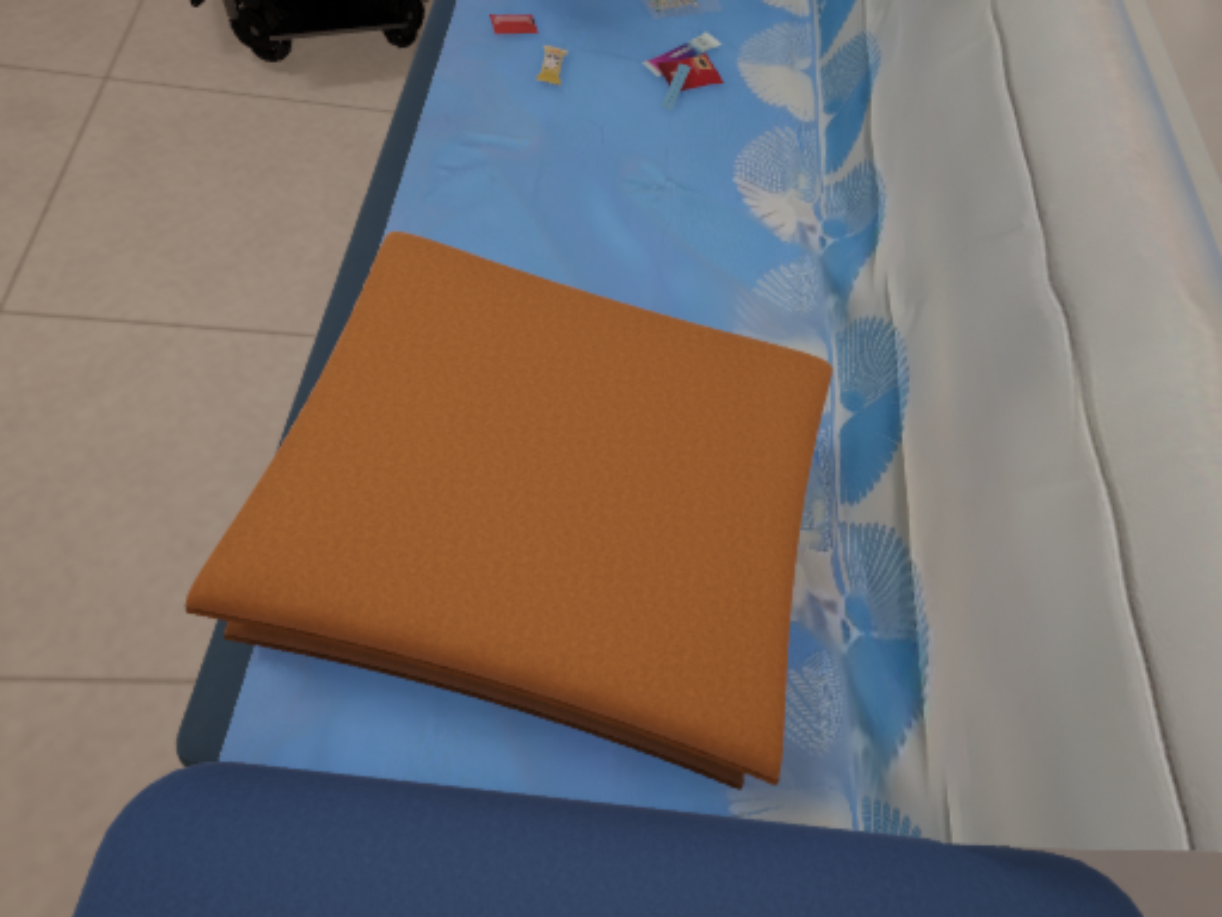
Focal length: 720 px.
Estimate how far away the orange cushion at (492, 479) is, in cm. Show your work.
Actual size ≈ 44.9 cm
Endpoints: (296, 422), (794, 568)
Size in pixels = √((794 − 296)² + (568 − 422)²) = 519 px
Distance from the camera = focal length × actual size ÷ size in pixels = 720 × 44.9 ÷ 519 = 62.3 cm
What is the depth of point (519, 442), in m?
0.637
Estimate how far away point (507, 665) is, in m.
0.567
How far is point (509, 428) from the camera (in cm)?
64.2
